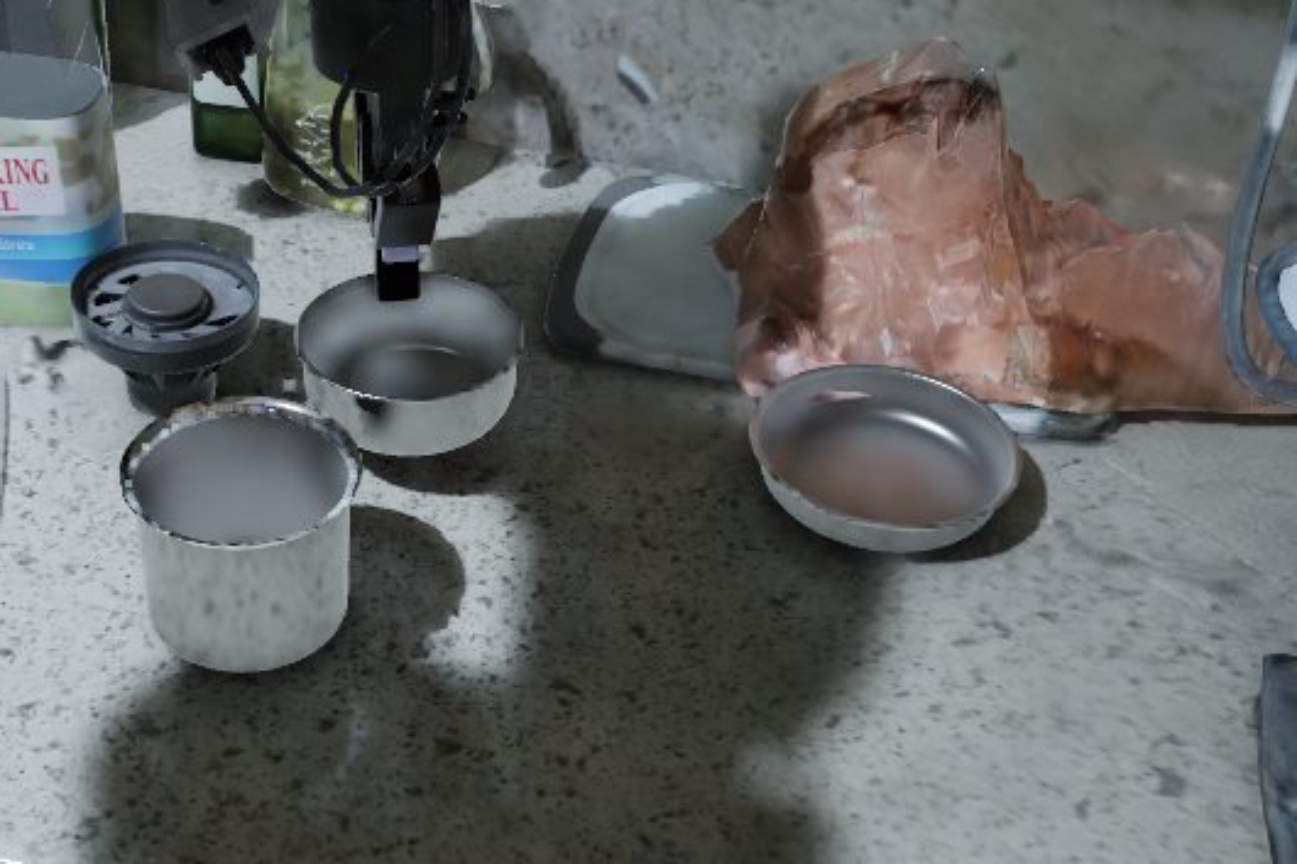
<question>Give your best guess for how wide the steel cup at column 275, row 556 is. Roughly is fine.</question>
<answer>Approx. 9 cm</answer>
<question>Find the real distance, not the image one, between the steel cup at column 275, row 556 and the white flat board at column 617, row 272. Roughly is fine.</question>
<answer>Approx. 36 cm</answer>
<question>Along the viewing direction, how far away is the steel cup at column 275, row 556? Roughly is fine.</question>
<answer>Approx. 81 cm</answer>
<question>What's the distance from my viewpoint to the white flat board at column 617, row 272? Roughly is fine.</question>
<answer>Approx. 111 cm</answer>
